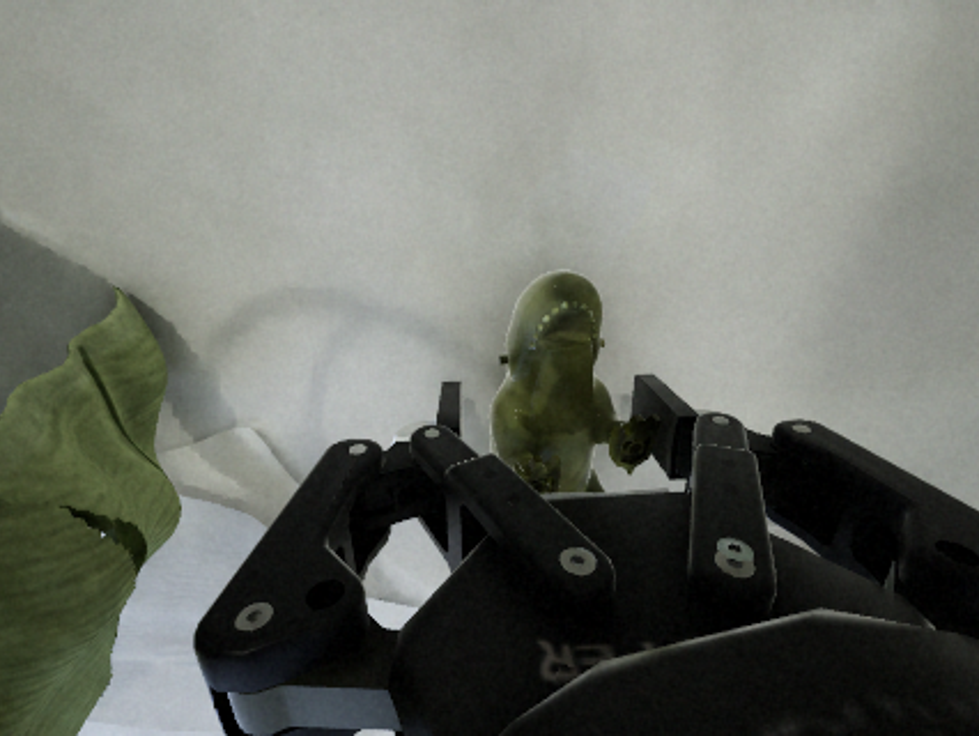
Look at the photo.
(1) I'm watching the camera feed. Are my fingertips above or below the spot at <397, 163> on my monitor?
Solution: Below.
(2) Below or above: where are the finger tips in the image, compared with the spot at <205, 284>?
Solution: Below.
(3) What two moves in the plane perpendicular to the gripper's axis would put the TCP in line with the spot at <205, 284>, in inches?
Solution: Left: 4.7 inches and up: 1.7 inches.
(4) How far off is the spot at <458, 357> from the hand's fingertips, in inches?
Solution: 1.5 inches.
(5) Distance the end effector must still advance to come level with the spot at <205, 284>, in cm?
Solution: 0.7 centimeters.
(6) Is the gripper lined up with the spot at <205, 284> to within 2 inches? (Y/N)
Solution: N.
